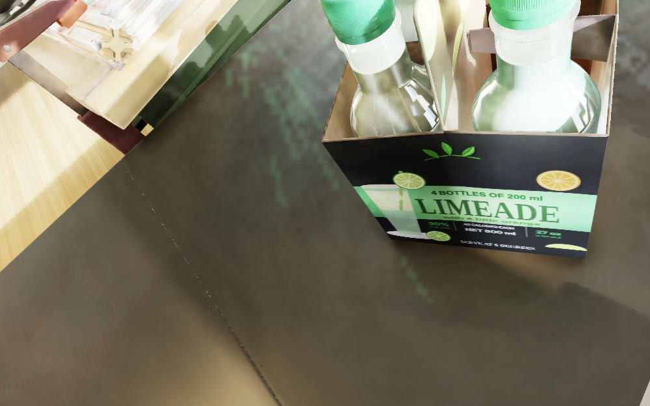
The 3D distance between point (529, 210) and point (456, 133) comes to 2.5 inches.
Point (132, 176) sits 16.8 inches from the camera.
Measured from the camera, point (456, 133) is 6.4 inches away.
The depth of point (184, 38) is 17.8 inches.
